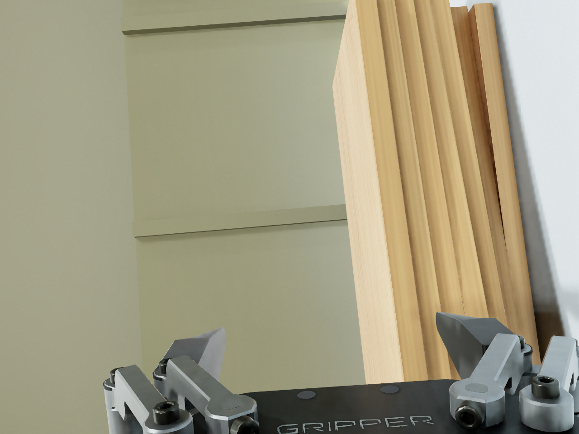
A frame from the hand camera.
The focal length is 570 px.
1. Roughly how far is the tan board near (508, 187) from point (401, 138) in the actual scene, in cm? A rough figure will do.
About 9 cm, straight-line.
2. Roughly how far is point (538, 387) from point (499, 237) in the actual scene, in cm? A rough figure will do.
About 23 cm, straight-line.
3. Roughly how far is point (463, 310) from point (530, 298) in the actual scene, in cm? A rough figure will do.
About 8 cm, straight-line.
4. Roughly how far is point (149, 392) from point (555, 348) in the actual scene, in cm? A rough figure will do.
About 10 cm, straight-line.
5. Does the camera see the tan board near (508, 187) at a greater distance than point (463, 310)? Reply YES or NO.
YES
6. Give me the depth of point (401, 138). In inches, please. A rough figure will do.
I'd say 11 in.
